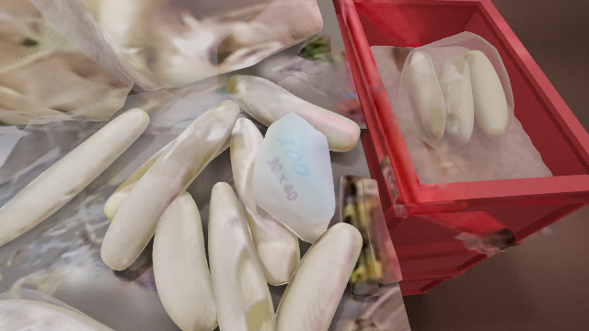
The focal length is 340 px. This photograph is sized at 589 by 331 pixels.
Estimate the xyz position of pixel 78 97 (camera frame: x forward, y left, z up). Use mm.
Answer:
(490, 311, 98)

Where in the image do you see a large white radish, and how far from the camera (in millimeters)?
[324,282], 428 millimeters

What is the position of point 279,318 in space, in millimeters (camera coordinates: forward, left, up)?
(416, 19, -187)

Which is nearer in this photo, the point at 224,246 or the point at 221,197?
the point at 224,246

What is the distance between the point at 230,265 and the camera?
42.3 cm

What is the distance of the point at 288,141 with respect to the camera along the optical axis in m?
0.472

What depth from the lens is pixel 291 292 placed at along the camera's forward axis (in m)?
0.431

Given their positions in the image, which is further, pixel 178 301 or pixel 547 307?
pixel 547 307

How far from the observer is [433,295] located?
130.2cm

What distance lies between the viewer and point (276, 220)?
0.462 metres

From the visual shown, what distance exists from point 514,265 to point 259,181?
1.423m

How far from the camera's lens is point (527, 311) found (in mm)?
1308

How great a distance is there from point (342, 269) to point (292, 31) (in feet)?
1.427

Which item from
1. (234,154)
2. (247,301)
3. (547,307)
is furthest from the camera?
(547,307)

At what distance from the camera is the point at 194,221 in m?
0.463

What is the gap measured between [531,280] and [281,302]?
138.8 cm

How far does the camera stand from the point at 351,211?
1.744 ft

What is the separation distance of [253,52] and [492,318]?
4.333 feet
